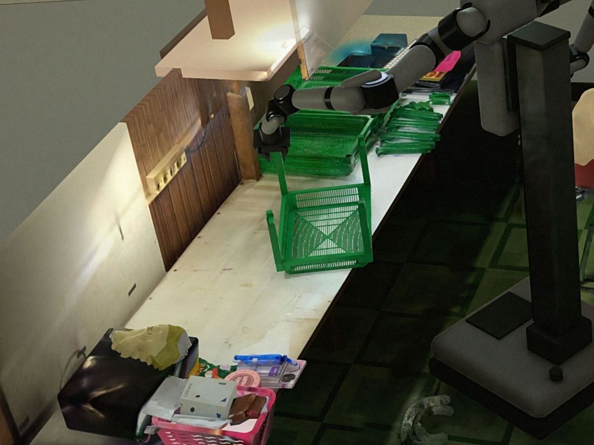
Out of the green plastic basket seen at 285,237 and the yellow green snack bag seen at 169,349, the one further from the camera is the green plastic basket.
From the viewpoint of this photo, the point at 101,339 is 3.24 m away.
The point at 327,68 sits deeper in the scene than the point at 315,98, by 1.00 m.
By my estimate, the point at 572,316 is 3.84 m from the camera.
The camera is separated from the point at 503,92 by 3.51 m.
The actual distance between the green plastic basket seen at 285,237 and the yellow green snack bag seen at 169,349 is close to 0.70 m.
